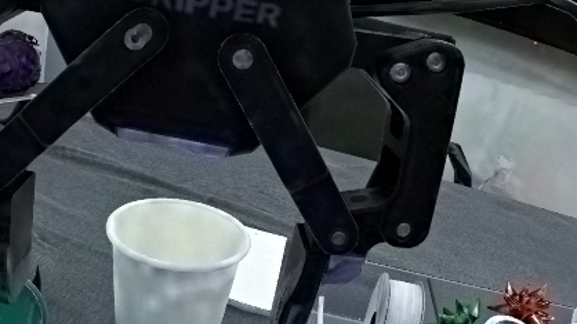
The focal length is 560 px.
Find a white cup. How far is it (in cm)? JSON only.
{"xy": [162, 290], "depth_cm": 30.3}
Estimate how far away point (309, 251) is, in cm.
15.9
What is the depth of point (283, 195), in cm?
71.5
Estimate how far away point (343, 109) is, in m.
1.574
